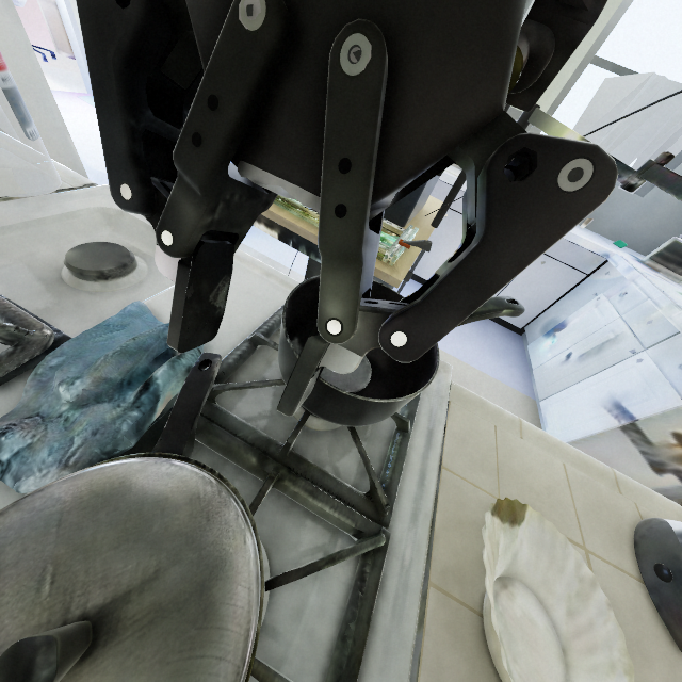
Q: Now determine: the surface at [139, 238] or the burner grate at [277, 451], which is farther from the camera?
A: surface at [139, 238]
Q: Compute the norm of the vector from the white fluted container at [541, 574] to the burner grate at [277, 451]. Report lengths in centimeters. Number only.
A: 29.2
Q: I'm wondering how far the surface at [128, 74] is from the surface at [191, 489]. Report lengths in centimeters. Number only.
A: 18.7
Q: Let me know how far beyond the surface at [328, 248] the white fluted container at [541, 574] sits along the viewing direction. Report lengths in centimeters. Number only.
A: 17.5
Q: What's the camera depth reading for the surface at [210, 326]? Report lengths in centimeters. Number only.
A: 10.5
Q: Find the distance between the surface at [35, 259] and the surface at [328, 248]. Report lengths in centimeters. Number only.
A: 56.2
Q: Depth-wise, which is further back, the surface at [191, 489] or the surface at [236, 341]?
A: surface at [236, 341]
Q: the depth at the surface at [35, 259]? Report lengths in centimeters. Number only.
A: 36.0
